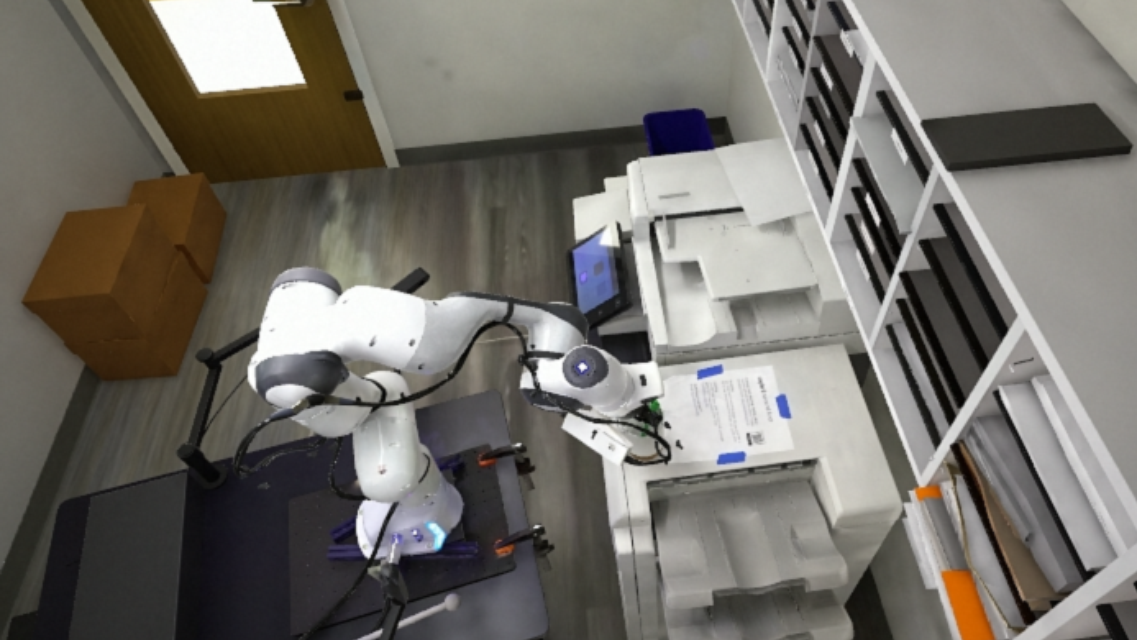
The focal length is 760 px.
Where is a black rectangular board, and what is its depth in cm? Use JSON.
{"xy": [955, 137], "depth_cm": 94.5}
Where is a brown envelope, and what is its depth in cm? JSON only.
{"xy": [1044, 591], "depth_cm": 81.2}
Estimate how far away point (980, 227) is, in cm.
86.3
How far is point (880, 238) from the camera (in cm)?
121.8
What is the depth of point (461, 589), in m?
1.56
